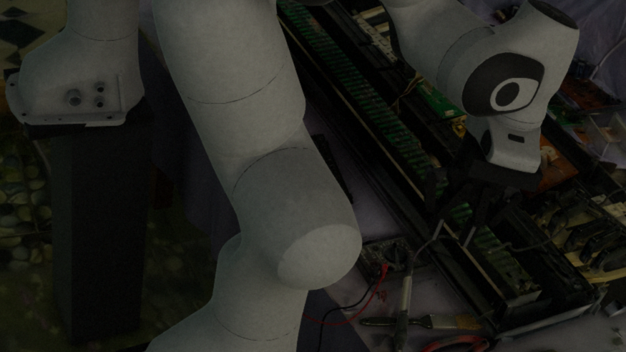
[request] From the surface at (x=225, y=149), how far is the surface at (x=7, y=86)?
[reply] ~0.81 meters
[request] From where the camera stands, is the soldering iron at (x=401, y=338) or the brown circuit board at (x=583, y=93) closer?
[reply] the soldering iron
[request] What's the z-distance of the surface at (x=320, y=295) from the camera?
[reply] ~1.45 meters
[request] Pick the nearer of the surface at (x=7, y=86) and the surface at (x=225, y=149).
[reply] the surface at (x=225, y=149)
